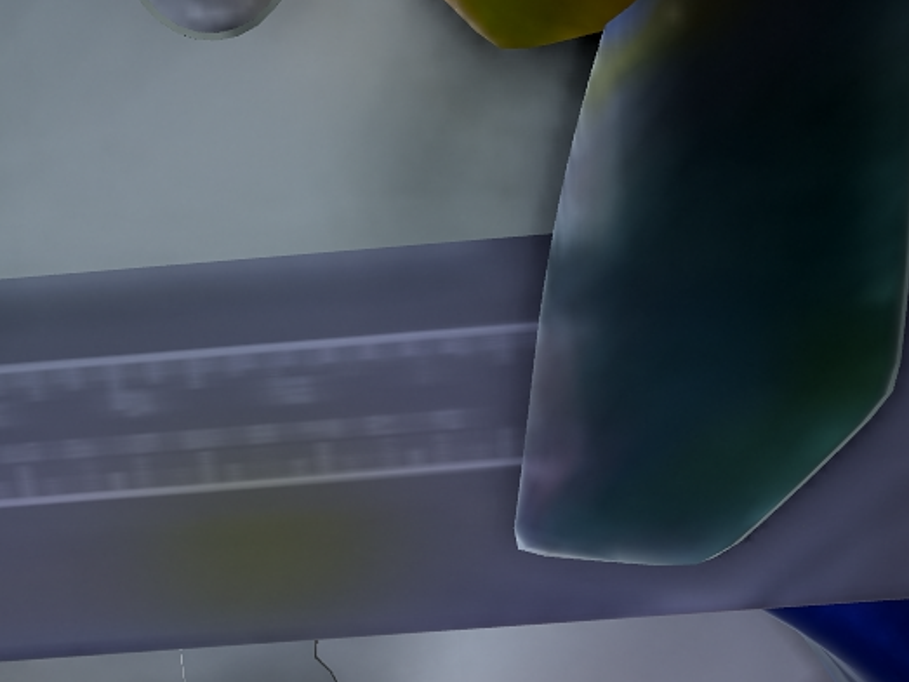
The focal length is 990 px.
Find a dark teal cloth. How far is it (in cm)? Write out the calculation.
Position in the image: (753, 134)
Opposite edges: (551, 246), (908, 288)
Size in pixels = √((908 − 551)² + (288 − 246)²) = 359 px
Actual size ≈ 5.5 cm
Distance from the camera = focal length × actual size / size in pixels = 990 × 5.5 / 359 = 15.2 cm
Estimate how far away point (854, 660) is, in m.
0.37
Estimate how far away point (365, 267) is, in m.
0.15
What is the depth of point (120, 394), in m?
0.16
